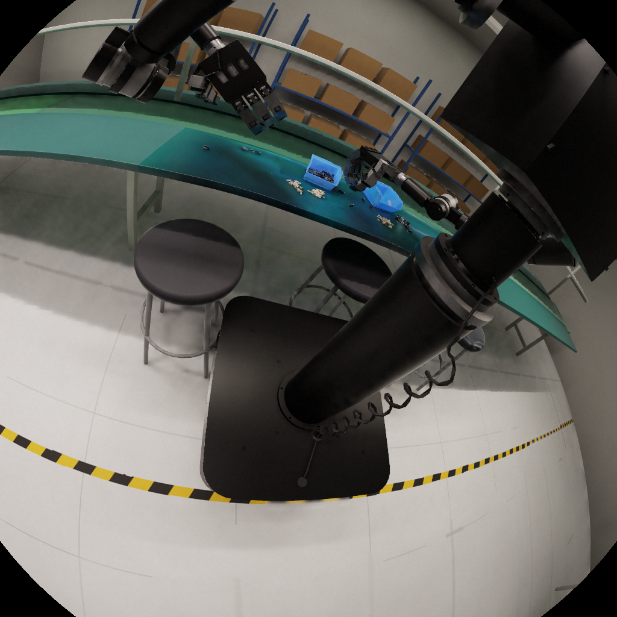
Report the point-to-point distance between the blue bin located at x=391, y=200 and the spot at x=522, y=301.
45.7 inches.
hey which is further back, the spot at x=83, y=136 or the spot at x=38, y=206
The spot at x=38, y=206.
depth from camera for the spot at x=526, y=129
5.2 inches.
If I drew a straight line from the spot at x=83, y=136 to the spot at x=184, y=487, how long would it be?
50.5 inches.
What's the extra depth of the spot at x=522, y=301 beyond the spot at x=150, y=172?
30.2 inches.
